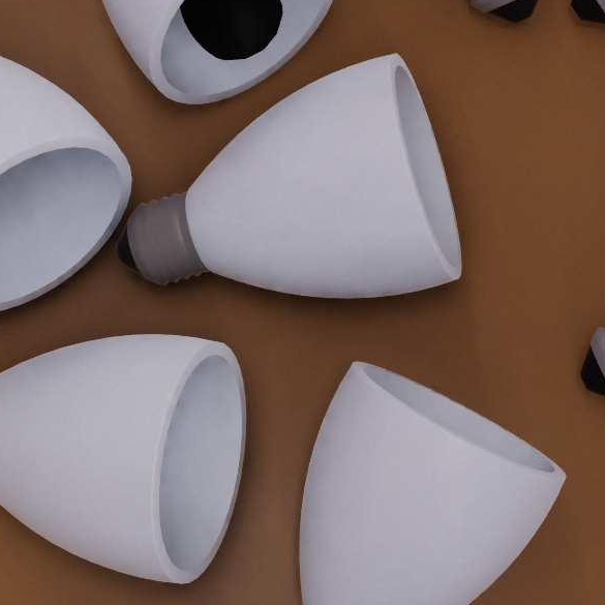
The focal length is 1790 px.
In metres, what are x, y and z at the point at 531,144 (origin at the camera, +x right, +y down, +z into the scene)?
(0.073, -0.050, 0.570)

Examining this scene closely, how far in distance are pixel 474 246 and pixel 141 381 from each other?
5.20 inches

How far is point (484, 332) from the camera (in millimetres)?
557

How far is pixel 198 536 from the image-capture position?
526 mm

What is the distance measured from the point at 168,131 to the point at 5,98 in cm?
7.8

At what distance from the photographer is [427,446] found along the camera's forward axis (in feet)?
1.572

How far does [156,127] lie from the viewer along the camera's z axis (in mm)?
570

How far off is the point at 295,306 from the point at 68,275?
71mm

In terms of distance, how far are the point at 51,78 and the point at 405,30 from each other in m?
0.115

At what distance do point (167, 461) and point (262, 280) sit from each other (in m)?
0.064

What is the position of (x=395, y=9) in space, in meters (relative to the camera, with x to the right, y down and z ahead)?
(0.030, -0.095, 0.579)

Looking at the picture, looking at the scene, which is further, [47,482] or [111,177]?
[111,177]

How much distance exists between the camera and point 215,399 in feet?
1.748

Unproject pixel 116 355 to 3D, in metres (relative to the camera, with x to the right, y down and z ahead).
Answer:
(-0.051, 0.015, 0.494)

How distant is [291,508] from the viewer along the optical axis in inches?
21.44

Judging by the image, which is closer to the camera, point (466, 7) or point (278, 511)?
point (278, 511)

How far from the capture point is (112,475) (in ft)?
1.562

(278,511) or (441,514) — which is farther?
(278,511)

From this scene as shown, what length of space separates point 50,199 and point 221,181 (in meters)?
0.066

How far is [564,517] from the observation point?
0.545m

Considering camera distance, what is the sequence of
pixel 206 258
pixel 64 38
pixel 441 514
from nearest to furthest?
pixel 441 514
pixel 206 258
pixel 64 38

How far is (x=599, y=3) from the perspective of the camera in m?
0.561

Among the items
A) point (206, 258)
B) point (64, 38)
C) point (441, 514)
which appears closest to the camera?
point (441, 514)
